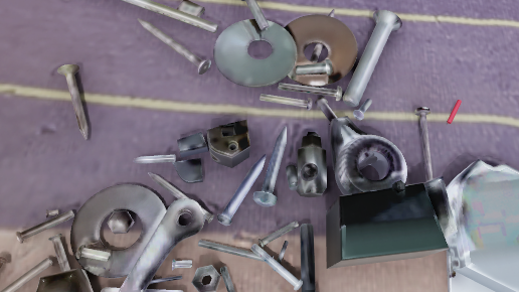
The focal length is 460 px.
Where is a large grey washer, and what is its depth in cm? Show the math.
Location: (239, 33)
Edges: (213, 53), (296, 53)
Size in pixels = 296 - 213 = 83 px
True size ≈ 2.9 cm
Depth = focal length · true size / size in pixels = 460 · 2.9 / 83 = 16.1 cm
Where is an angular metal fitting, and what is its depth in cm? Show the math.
Location: (233, 148)
Edges: (226, 123), (233, 167)
Size in pixels = √((233 - 226)² + (167 - 123)²) = 45 px
True size ≈ 1.4 cm
Depth = focal length · true size / size in pixels = 460 · 1.4 / 45 = 14.3 cm
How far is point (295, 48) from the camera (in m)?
0.163
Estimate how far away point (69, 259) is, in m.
0.128
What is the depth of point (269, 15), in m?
0.174
